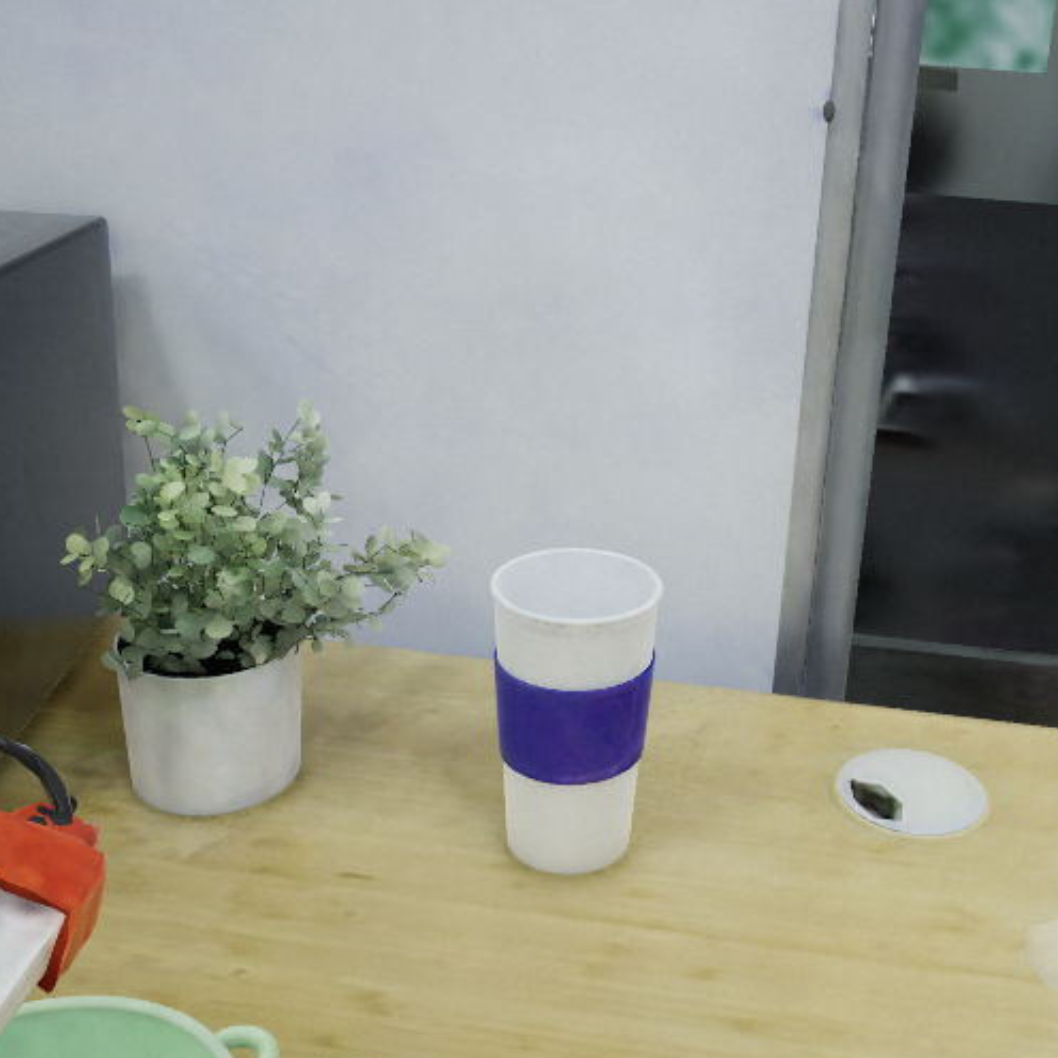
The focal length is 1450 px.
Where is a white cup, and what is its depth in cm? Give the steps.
Location: (600, 611)
Endpoints: (576, 548), (576, 874)
Apparent size = 874 - 548 = 326 px
Physical size ≈ 17.6 cm
Distance = focal length × physical size / apparent size = 1450 × 17.6 / 326 = 78.3 cm
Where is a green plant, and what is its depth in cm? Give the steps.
Location: (242, 666)
Endpoints: (124, 714), (321, 433)
Apparent size = √((321 - 124)² + (714 - 433)²) = 343 px
Physical size ≈ 18.8 cm
Distance = focal length × physical size / apparent size = 1450 × 18.8 / 343 = 79.5 cm
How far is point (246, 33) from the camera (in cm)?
93.7
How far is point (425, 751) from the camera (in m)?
0.888
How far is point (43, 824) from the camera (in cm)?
40.5
